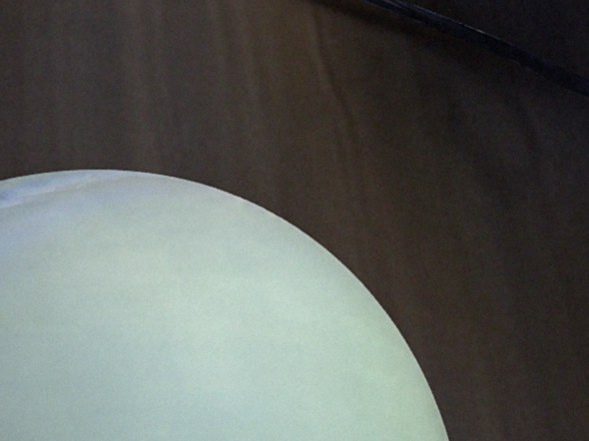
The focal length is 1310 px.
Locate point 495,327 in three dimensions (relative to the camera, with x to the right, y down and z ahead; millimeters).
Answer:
(77, 41, 500)

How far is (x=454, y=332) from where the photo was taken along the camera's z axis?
49.6 centimetres

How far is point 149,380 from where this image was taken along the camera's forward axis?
0.975ft

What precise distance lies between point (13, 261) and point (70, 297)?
2.0 cm

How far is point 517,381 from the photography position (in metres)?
0.49

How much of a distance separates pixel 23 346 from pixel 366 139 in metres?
0.26

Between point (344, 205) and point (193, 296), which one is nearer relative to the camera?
point (193, 296)

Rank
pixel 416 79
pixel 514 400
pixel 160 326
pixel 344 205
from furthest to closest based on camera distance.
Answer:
pixel 416 79, pixel 344 205, pixel 514 400, pixel 160 326

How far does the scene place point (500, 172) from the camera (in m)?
0.54

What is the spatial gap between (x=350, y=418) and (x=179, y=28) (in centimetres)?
27.8

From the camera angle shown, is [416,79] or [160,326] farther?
[416,79]

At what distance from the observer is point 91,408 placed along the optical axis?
0.961 ft

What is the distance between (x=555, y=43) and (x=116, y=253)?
314 millimetres

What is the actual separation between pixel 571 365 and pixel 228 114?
0.17 m

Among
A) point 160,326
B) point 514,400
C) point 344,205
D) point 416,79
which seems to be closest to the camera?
point 160,326

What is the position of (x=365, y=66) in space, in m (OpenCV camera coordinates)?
(0.030, -0.066, 0.557)

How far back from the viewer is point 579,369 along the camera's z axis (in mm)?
495

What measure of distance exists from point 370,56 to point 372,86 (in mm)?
16

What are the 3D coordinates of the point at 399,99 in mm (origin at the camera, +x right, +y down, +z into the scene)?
(44, -51, 550)

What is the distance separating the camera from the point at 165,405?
11.62 inches

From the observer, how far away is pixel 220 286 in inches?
12.51

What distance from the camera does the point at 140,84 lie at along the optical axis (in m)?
0.54

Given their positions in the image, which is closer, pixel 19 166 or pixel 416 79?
pixel 19 166
